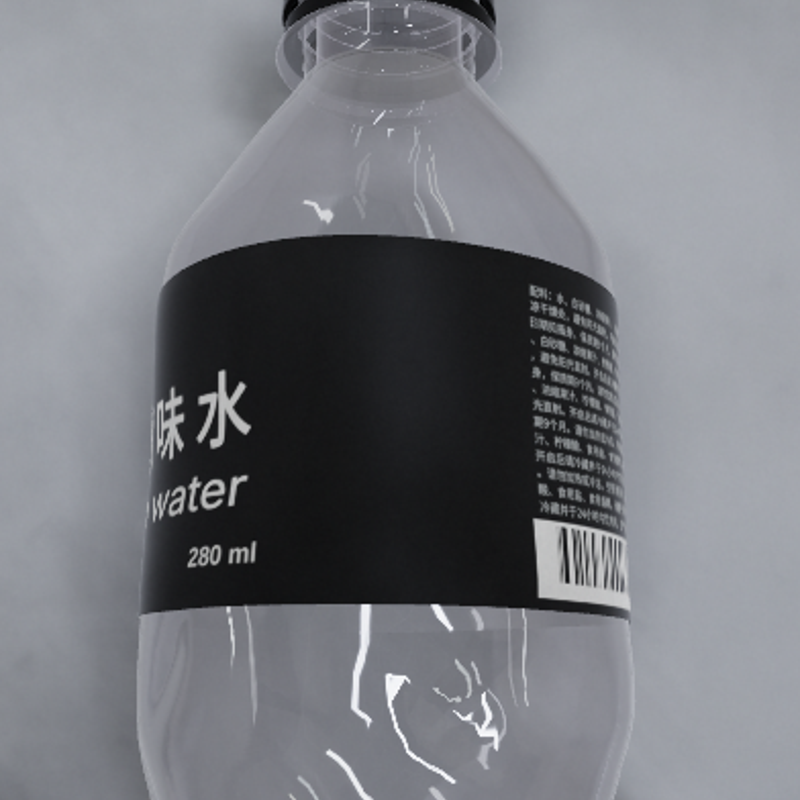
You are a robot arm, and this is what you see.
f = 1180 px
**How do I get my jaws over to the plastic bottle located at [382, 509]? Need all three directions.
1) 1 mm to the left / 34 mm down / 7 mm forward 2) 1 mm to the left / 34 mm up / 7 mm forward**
2) 1 mm to the left / 34 mm up / 7 mm forward

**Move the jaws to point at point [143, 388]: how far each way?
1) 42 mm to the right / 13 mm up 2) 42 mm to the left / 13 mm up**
2) 42 mm to the left / 13 mm up

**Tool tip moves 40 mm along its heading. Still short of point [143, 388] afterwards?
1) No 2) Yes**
2) Yes

